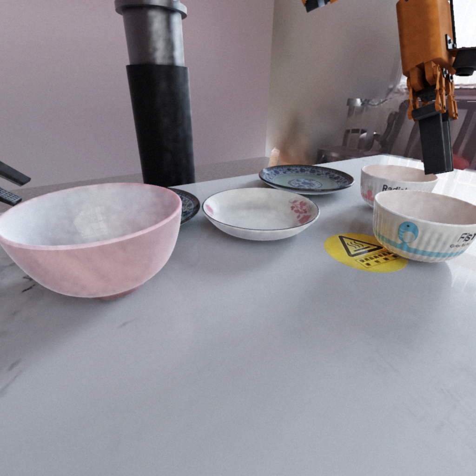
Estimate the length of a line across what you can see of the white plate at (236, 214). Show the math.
Real size: about 15.9 cm
Opposite edges: (203, 213), (319, 213)
Size in the image = 319 - 203 = 116 px
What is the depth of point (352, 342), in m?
0.218
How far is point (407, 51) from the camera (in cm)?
32.1
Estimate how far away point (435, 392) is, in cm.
18.2
